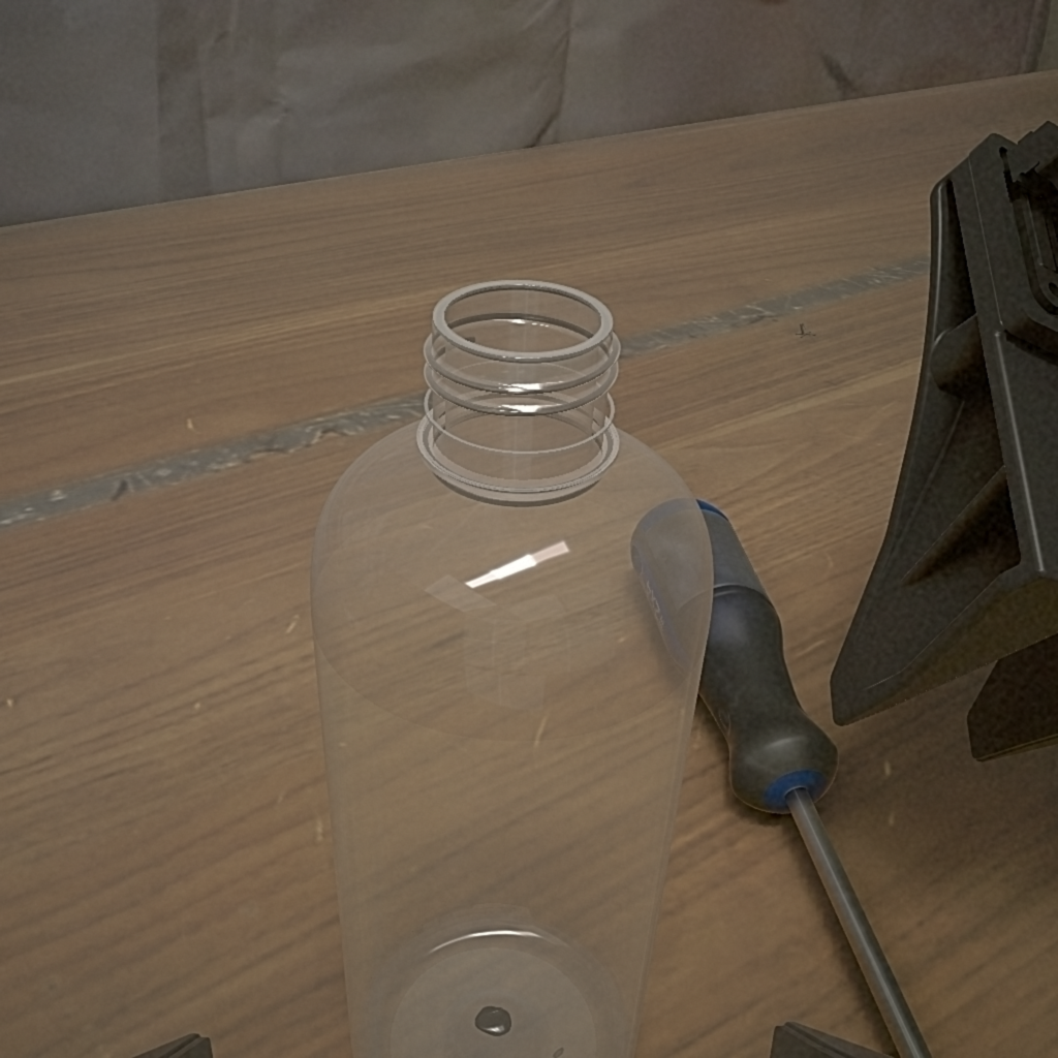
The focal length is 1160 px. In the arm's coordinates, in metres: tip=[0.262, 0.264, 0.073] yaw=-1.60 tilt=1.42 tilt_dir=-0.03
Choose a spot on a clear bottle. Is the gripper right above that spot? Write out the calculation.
Clear bottle: pixel (567, 676)
Spot straight below the gripper: below the picture
Error right in the picture ~ 0.009 m
Error up in the picture ~ 0.029 m
Picture right, in the arm's axes = (cos(yaw), sin(yaw)) = (cos(-1.60), sin(-1.60)) = (-0.029, -1.000)
Picture up, in the arm's axes = (-sin(yaw), cos(yaw)) = (1.000, -0.029)
Move = error right * picture right + error up * picture up = 0.009 * (-0.029, -1.000) + 0.029 * (1.000, -0.029) = (0.029, -0.010) m
Goal = tip + move = (0.262, 0.264) + (0.029, -0.010) = (0.291, 0.254) m
Distance to move = sqrt(0.029**2 + (-0.010)**2) = 0.031 m
Lined up (within 0.02 m)? 0.031 >= 0.02, so no
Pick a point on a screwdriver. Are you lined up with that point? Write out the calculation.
Screwdriver: pixel (749, 706)
Spot straight below the gripper: below the picture
Error right in the picture ~ 0.070 m
Error up in the picture ~ 0.137 m
Picture right, in the arm's axes = (cos(yaw), sin(yaw)) = (cos(-1.60), sin(-1.60)) = (-0.029, -1.000)
Picture up, in the arm's axes = (-sin(yaw), cos(yaw)) = (1.000, -0.029)
Move = error right * picture right + error up * picture up = 0.070 * (-0.029, -1.000) + 0.137 * (1.000, -0.029) = (0.135, -0.074) m
Goal = tip + move = (0.262, 0.264) + (0.135, -0.074) = (0.397, 0.190) m
Distance to move = sqrt(0.135**2 + (-0.074)**2) = 0.154 m
Lined up (within 0.02 m)? 0.154 >= 0.02, so no
